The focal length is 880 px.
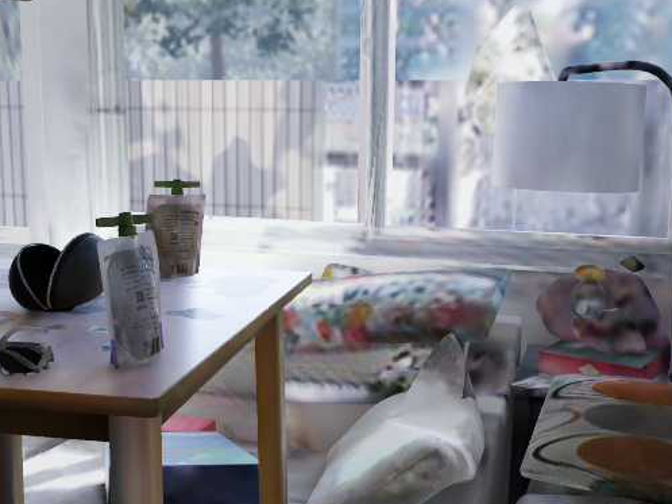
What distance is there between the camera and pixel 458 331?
81.96 inches

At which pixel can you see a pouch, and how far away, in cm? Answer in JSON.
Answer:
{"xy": [139, 331], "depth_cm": 76.1}

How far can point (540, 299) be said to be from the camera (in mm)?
2297

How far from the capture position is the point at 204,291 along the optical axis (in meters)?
1.104

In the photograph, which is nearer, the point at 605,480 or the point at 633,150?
the point at 605,480

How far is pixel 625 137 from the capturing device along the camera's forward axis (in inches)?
80.38

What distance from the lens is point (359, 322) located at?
2.183 metres

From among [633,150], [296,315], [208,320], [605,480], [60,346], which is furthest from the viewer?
[296,315]

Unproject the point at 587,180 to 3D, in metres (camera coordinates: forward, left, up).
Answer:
(2.031, -0.580, 0.165)

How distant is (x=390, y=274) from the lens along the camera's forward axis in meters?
2.276

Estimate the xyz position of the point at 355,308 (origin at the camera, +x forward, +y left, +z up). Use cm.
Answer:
(220.3, -4.9, -14.2)

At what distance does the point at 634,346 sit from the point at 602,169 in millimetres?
455

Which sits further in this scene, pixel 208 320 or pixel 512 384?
pixel 512 384

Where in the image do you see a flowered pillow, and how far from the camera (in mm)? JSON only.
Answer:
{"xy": [454, 300], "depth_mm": 2123}

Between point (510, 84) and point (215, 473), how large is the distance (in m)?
1.124

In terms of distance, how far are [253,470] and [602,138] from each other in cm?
107.8

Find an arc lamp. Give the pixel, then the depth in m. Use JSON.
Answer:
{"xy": [595, 135], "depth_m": 2.016}

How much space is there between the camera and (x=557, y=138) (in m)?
2.029

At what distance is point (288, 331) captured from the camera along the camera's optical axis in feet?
7.481

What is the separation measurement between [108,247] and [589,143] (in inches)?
59.36

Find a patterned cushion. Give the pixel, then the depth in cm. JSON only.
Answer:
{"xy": [669, 439], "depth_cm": 164.3}
